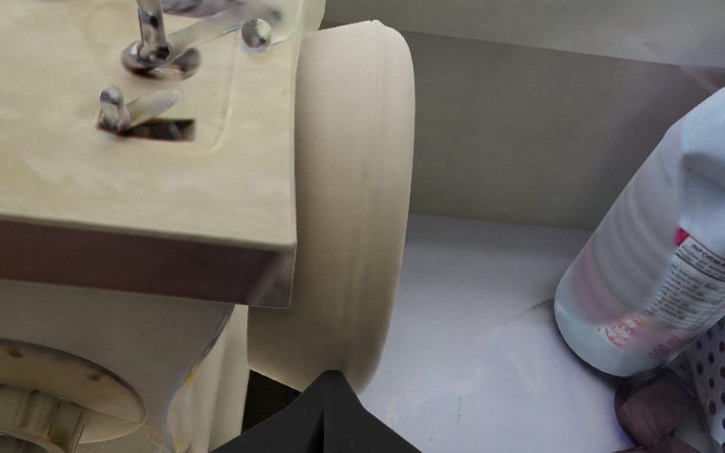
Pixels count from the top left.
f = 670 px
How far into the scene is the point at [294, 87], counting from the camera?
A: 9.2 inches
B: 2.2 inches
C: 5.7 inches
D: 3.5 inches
C
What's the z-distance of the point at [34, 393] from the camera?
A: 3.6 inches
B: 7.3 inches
B
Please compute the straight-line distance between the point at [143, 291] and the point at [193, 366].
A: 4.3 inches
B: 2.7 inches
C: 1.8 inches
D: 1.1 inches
C
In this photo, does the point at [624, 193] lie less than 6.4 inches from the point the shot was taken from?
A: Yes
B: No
B
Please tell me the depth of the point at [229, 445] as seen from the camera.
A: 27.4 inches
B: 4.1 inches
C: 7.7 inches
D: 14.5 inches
B
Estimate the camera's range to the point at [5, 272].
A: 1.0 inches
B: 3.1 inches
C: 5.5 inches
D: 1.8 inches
C
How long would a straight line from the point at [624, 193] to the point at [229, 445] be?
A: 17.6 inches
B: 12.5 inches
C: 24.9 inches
B
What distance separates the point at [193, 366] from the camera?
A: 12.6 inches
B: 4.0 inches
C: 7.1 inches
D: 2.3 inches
C
